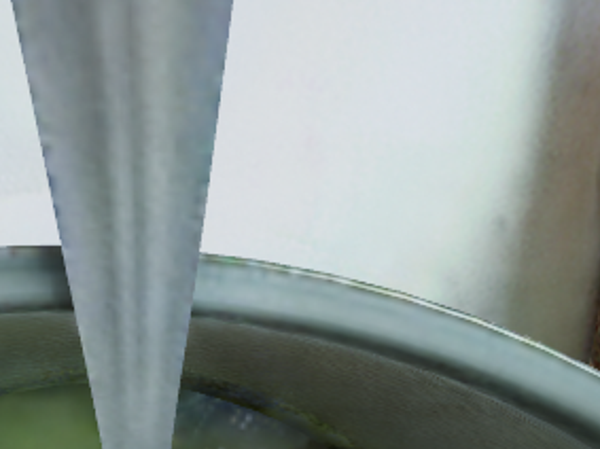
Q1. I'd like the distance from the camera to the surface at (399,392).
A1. approximately 0.149 metres

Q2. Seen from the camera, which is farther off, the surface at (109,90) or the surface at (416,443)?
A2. the surface at (416,443)

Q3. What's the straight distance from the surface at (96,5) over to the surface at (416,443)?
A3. approximately 0.143 metres

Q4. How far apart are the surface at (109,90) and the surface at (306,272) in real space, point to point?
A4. approximately 0.038 metres

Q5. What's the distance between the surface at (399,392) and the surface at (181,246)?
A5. approximately 0.087 metres

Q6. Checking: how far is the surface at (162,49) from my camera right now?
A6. approximately 0.063 metres

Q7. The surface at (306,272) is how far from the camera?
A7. approximately 0.089 metres

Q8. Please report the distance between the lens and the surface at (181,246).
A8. approximately 0.078 metres

